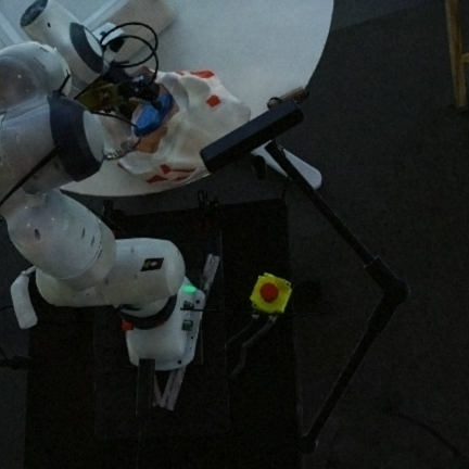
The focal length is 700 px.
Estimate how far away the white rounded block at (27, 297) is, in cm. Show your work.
Actual size ≈ 11.0 cm
Endpoints: (20, 272), (35, 324)
Apparent size = √((35 − 20)² + (324 − 272)²) = 54 px
Distance = focal length × actual size / apparent size = 700 × 11.0 / 54 = 142.6 cm
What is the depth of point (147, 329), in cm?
138.4
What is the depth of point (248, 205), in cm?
156.9
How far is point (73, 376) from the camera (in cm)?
155.1
